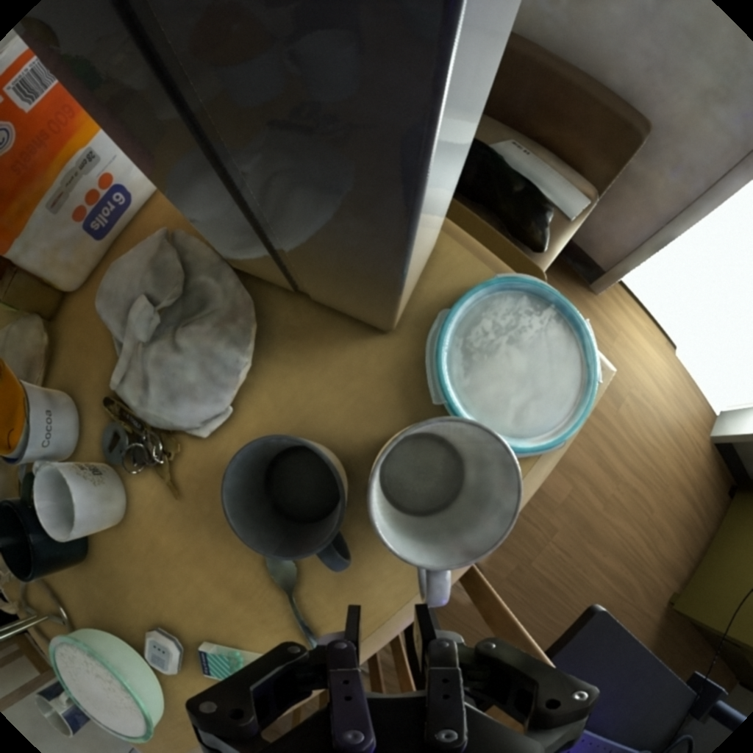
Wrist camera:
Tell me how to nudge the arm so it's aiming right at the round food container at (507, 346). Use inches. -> Right: 4.3 inches and up: 6.9 inches
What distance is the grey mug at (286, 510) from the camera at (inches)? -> 11.4 inches
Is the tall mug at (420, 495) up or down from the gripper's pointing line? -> Up
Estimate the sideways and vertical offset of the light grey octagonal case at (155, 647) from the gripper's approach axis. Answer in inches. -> Left: 9.8 inches and down: 6.0 inches
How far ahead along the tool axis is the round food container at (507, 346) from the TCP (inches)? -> 4.4 inches
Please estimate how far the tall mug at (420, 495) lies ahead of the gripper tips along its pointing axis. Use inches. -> 5.1 inches
